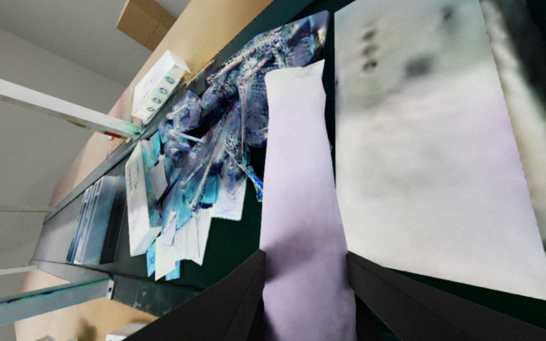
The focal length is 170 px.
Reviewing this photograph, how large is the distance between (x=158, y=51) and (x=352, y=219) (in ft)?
3.26

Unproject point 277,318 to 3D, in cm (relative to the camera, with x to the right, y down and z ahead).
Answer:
(0.2, 4.6, 5.5)

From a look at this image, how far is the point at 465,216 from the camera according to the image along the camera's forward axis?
0.334 feet

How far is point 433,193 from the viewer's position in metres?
0.11

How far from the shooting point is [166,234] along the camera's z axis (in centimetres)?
37.6

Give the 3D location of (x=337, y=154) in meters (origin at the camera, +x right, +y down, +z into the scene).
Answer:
(0.062, -0.015, 0.160)

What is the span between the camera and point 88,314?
21.30 inches

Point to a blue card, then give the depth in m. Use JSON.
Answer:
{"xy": [174, 200], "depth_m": 0.380}

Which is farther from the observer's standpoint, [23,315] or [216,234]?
[23,315]

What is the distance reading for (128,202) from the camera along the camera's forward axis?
0.48m

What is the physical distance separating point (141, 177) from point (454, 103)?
0.58m

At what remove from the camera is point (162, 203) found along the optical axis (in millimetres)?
439

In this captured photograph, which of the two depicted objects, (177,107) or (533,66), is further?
(177,107)

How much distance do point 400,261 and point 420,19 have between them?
19.8cm

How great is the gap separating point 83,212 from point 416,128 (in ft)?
3.16

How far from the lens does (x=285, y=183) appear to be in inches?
2.80

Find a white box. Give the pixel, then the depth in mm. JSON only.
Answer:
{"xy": [155, 90], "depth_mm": 521}

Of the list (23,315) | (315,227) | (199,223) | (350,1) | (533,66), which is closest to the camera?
(315,227)

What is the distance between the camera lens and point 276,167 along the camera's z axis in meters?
0.08
